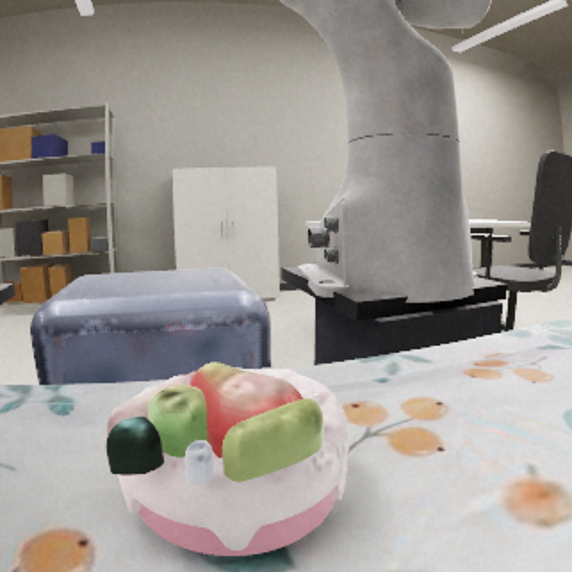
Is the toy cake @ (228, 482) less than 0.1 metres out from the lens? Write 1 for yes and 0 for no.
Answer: 1
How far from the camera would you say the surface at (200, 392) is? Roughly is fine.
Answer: 0.10 metres
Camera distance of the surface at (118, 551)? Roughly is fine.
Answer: 0.09 metres
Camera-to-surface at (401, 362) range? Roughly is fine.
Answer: 0.22 metres
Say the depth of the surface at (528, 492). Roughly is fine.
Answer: 0.10 metres
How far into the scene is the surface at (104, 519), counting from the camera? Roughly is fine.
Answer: 0.10 metres
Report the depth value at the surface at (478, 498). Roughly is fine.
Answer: 0.11 metres
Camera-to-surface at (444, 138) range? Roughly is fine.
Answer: 0.32 metres
